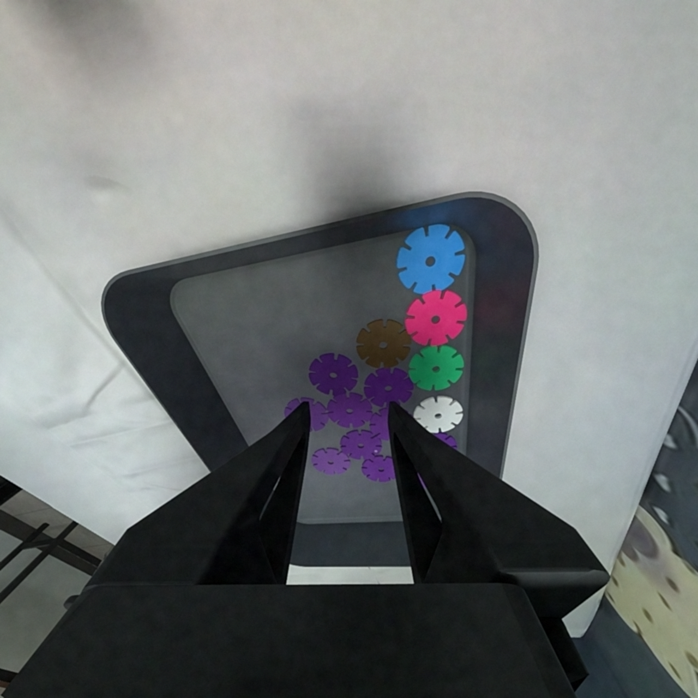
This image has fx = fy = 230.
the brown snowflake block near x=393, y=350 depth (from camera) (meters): 0.14
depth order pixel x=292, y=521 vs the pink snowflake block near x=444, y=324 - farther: pink snowflake block near x=444, y=324
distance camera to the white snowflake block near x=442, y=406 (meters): 0.15
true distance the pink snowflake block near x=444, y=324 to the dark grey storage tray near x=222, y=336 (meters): 0.13
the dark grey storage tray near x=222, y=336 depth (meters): 0.14
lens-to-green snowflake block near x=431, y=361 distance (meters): 0.14
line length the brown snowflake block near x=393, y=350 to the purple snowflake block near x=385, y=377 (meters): 0.02
